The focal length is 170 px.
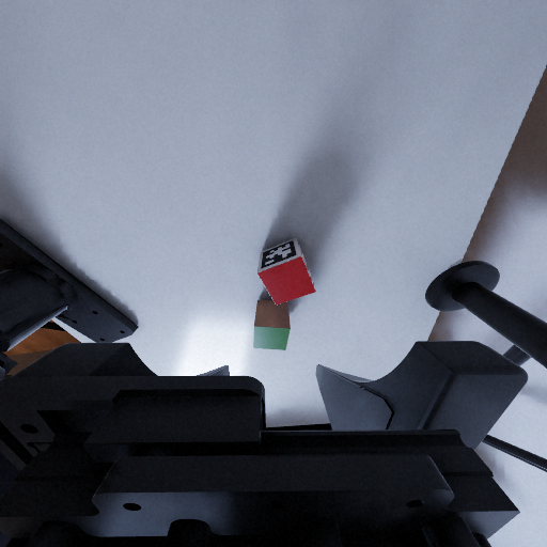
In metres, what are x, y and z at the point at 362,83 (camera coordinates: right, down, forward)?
(0.059, -0.126, 0.112)

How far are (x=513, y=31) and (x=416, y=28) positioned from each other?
0.06 metres

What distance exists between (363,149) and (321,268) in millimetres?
109

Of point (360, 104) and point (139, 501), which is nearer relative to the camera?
point (139, 501)

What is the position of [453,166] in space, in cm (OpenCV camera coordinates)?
(14.5, -8.6, 13.6)

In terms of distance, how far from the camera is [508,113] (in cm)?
11.9

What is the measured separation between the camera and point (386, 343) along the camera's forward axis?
0.846 feet

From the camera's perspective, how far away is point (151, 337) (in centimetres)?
25.3

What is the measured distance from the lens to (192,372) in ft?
1.00

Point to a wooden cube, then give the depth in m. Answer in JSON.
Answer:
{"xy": [267, 337], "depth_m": 0.185}

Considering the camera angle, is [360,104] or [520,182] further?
[520,182]

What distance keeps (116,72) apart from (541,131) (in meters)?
0.41

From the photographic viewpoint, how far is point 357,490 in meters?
0.02

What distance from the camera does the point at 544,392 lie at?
225mm

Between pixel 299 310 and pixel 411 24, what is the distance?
0.23m

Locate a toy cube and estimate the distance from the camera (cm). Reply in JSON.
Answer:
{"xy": [292, 284], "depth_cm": 14.8}

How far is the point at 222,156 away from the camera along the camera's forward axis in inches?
5.25

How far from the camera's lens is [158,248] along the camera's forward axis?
176 mm

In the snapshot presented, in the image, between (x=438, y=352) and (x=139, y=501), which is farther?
(x=438, y=352)
